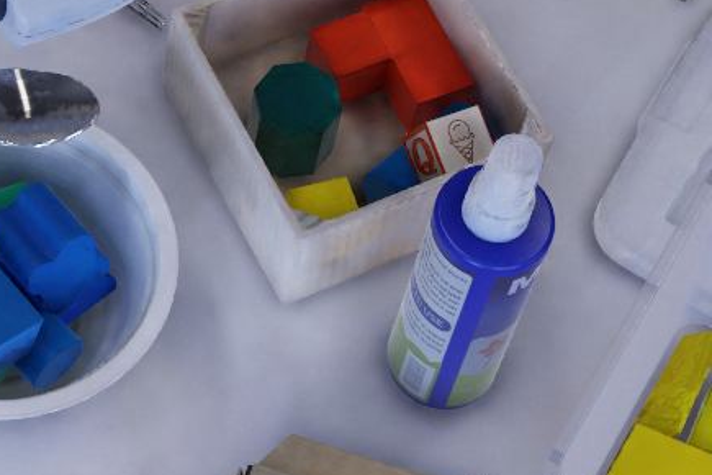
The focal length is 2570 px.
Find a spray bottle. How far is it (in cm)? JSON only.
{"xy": [455, 316], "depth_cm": 107.9}
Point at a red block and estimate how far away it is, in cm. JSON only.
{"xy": [416, 28], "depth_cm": 121.7}
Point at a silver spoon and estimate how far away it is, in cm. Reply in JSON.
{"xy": [10, 99], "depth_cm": 107.0}
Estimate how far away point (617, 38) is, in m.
1.26
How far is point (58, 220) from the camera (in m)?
1.11
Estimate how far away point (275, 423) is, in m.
1.15
